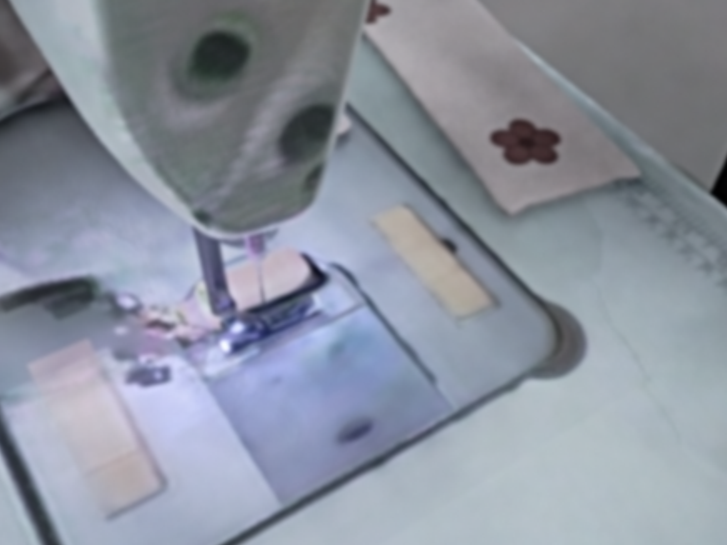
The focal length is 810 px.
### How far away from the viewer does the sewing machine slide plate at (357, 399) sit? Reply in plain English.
Looks like 26.6 cm.

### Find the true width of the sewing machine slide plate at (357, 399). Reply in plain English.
My estimate is 6.3 cm.

